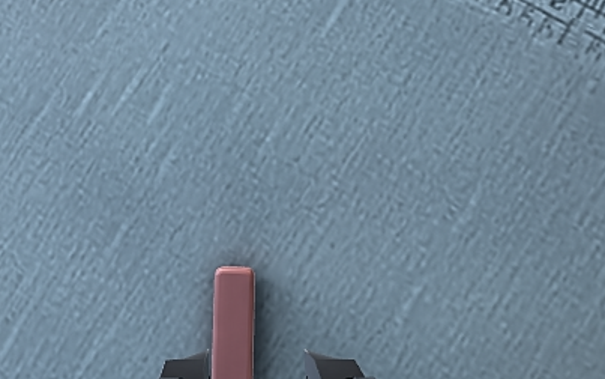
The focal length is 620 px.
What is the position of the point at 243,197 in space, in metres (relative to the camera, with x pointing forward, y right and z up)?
(0.273, -0.027, -0.003)

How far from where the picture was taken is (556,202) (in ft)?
0.90

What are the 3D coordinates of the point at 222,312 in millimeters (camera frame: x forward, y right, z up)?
(261, -34, -51)

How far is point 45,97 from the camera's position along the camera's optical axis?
273mm

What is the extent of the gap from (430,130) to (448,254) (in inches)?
2.10

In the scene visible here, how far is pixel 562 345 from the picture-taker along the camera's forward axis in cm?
27.3

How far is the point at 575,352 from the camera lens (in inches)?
10.75

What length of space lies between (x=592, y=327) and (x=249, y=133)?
16.0 centimetres

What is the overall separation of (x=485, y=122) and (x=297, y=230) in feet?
0.30

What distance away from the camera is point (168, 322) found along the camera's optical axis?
0.27 meters

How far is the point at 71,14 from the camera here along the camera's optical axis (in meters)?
0.28

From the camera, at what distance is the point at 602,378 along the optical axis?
273 millimetres

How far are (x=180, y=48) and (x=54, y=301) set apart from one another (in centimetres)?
12.8

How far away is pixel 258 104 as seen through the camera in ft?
0.90

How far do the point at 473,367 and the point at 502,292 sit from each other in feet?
0.11

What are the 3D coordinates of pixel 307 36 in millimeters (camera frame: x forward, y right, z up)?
(276, 1, 69)

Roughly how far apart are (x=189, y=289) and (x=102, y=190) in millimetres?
60

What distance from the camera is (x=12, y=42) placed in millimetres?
274
